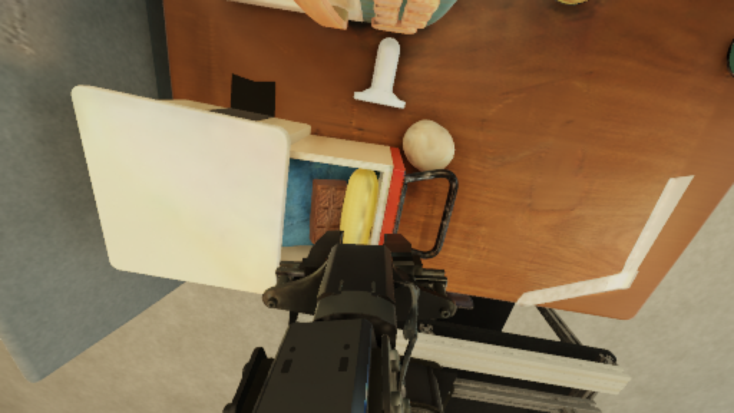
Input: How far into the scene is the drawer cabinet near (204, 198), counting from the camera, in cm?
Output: Around 20.4 cm.
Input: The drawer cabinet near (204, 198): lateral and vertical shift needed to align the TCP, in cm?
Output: 12.2 cm left / 2.8 cm up.
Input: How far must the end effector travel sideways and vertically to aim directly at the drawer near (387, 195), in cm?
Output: 1.9 cm right / 2.6 cm up.
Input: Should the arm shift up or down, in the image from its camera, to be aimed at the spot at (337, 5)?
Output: Up.
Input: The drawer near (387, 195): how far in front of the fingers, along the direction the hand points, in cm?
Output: Around 2.8 cm.
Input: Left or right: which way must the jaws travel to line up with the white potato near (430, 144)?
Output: Right.
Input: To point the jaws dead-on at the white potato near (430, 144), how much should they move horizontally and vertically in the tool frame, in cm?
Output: 6.1 cm right / 5.8 cm up.
